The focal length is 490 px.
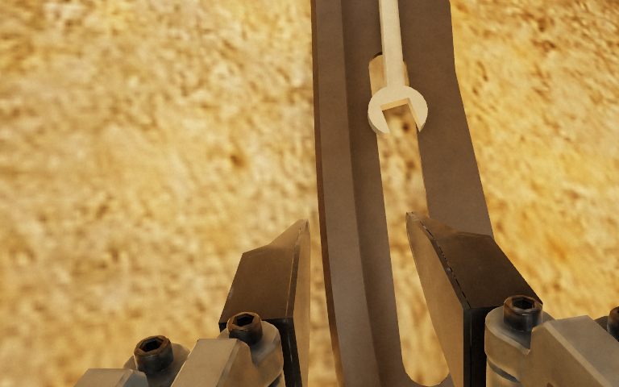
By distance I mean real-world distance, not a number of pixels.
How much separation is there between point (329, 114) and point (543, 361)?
12.7cm

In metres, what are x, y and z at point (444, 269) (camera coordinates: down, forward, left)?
(0.014, 0.090, -0.025)

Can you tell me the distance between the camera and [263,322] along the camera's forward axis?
7.7 cm

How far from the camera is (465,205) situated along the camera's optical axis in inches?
7.01

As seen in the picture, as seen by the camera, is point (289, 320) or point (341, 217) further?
point (341, 217)

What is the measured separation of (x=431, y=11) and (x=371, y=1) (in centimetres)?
2.7

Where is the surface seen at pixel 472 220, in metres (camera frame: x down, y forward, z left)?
(0.010, 0.176, -0.059)

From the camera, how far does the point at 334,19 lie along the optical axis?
0.19 m

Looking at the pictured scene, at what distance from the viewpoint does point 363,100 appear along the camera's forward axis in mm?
198

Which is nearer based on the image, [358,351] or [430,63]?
[358,351]

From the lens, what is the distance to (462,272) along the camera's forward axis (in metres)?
0.09

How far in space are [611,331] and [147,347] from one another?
64mm

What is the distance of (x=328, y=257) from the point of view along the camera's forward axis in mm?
156

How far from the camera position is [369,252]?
0.572 ft

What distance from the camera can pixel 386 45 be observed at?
0.663ft

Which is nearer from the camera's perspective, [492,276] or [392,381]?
[492,276]

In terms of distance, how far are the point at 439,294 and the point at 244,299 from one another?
0.127ft
